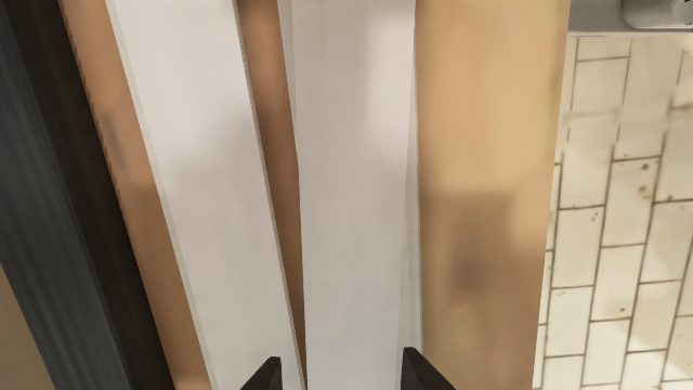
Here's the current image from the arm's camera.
The point at 22,156 to the long white strip at 340,168, how far?

approximately 2.9 inches

Looking at this photo, what's the depth of the long white strip at 340,168?

approximately 3.9 inches

between the point at 653,8 and the point at 235,376 which is further from camera

the point at 653,8

Quick one: depth of the point at 22,156?

approximately 3.5 inches

From the camera, how far is the point at 174,92?

approximately 3.8 inches

Find the depth of the point at 380,28.

approximately 3.4 inches

Quick one: depth of the point at 87,198?

approximately 3.9 inches

